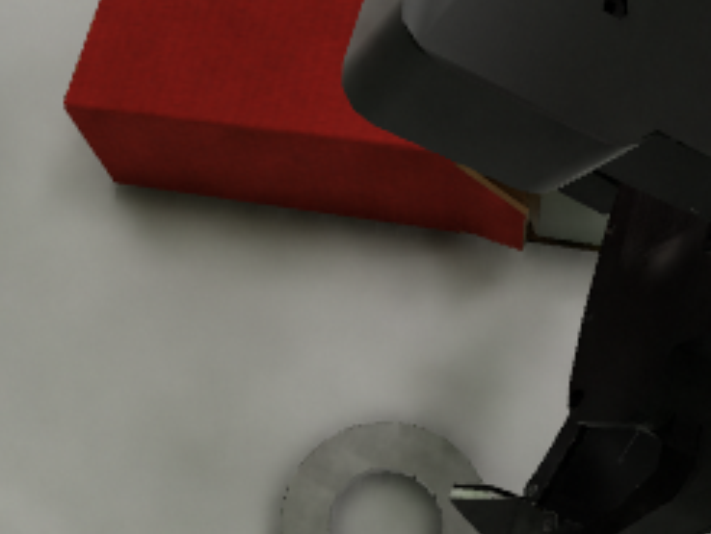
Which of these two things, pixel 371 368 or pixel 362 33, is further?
pixel 371 368

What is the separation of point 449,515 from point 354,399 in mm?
62

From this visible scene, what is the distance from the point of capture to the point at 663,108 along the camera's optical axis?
0.578ft

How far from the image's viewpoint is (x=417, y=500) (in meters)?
0.405

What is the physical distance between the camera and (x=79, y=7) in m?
0.526

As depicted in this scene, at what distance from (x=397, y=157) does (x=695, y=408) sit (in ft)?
0.607

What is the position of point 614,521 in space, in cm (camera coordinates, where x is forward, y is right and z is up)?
(25.4, 6.3, -6.2)

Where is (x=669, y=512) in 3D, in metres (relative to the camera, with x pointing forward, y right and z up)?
(0.245, 0.073, -0.058)

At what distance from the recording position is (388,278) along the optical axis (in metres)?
0.445

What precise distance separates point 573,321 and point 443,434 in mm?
71

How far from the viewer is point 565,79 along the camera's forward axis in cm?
17.1

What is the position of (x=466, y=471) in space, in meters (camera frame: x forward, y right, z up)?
(0.400, 0.043, -0.080)

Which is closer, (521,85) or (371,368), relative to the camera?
(521,85)

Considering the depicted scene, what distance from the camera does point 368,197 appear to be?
436 mm

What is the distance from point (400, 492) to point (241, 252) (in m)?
0.129

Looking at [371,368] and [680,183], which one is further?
[371,368]

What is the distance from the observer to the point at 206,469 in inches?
16.49

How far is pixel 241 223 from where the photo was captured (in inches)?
18.28

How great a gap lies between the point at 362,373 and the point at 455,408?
0.133 feet

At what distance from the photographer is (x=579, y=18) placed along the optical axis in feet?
0.572
